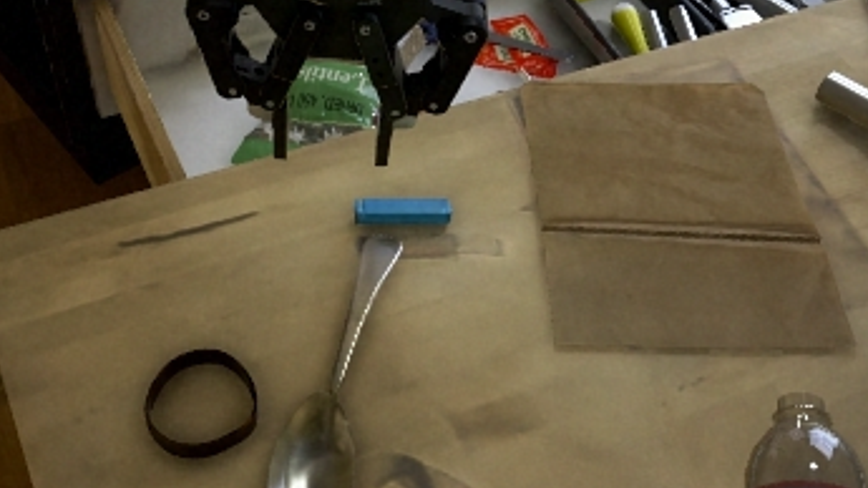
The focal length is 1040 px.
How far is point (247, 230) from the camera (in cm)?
60.7
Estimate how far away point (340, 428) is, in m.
0.523
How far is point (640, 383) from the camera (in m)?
0.556
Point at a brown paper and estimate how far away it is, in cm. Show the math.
Location: (627, 187)
Edge pixels: (541, 215), (809, 215)
Size in the image = 809 − 541 = 268 px
Real size ≈ 16.4 cm
Depth = focal length × real size ÷ size in the image = 1040 × 16.4 ÷ 268 = 63.6 cm
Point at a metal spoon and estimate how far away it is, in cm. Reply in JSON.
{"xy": [310, 484], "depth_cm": 50.8}
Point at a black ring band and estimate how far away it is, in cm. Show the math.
Location: (227, 443)
Edge pixels: (148, 429), (251, 378)
Size in the image = √((251 − 148)² + (429 − 378)²) = 115 px
Real size ≈ 5.7 cm
Depth = focal length × real size ÷ size in the image = 1040 × 5.7 ÷ 115 = 51.5 cm
